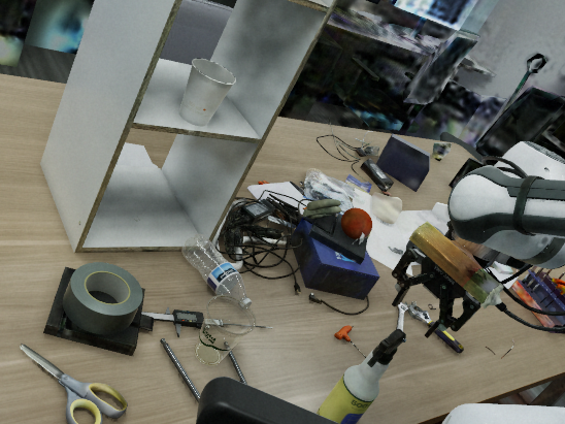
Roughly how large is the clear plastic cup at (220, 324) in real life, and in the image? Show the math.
Real span ≈ 12.5 cm
Opposite edges: (194, 350), (244, 302)
Span in pixels = √((244 − 194)² + (350 − 302)²) = 69 px
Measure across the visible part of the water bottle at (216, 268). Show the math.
Real span ≈ 6.3 cm
Opposite edges: (204, 280), (226, 260)
Span in pixels = √((226 − 204)² + (280 − 260)²) = 30 px
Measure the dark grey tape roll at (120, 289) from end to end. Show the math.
Real span ≈ 12.5 cm
Opposite edges: (68, 285), (136, 312)
Span in pixels = √((136 − 68)² + (312 − 285)²) = 73 px
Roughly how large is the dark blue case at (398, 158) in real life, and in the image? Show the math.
Real span ≈ 18.6 cm
Opposite edges: (382, 150), (426, 174)
Span in pixels = √((426 − 382)² + (174 − 150)²) = 50 px
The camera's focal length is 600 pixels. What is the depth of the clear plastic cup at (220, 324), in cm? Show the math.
Depth = focal length × real span / span in pixels = 600 × 12.5 / 69 = 108.7 cm
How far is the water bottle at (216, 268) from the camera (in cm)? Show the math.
Depth = focal length × real span / span in pixels = 600 × 6.3 / 30 = 126.0 cm
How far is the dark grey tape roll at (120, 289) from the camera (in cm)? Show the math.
Depth = focal length × real span / span in pixels = 600 × 12.5 / 73 = 102.7 cm
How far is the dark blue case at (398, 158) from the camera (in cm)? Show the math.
Depth = focal length × real span / span in pixels = 600 × 18.6 / 50 = 223.2 cm
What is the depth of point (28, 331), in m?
0.996
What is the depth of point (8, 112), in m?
1.482
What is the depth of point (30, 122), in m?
1.492
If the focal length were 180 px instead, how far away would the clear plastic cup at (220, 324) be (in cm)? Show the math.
Depth = focal length × real span / span in pixels = 180 × 12.5 / 69 = 32.6 cm
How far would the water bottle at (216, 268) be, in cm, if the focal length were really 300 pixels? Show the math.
Depth = focal length × real span / span in pixels = 300 × 6.3 / 30 = 63.0 cm
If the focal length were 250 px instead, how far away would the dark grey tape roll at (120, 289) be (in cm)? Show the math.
Depth = focal length × real span / span in pixels = 250 × 12.5 / 73 = 42.8 cm
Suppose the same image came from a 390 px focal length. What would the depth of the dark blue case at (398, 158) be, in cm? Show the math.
Depth = focal length × real span / span in pixels = 390 × 18.6 / 50 = 145.1 cm
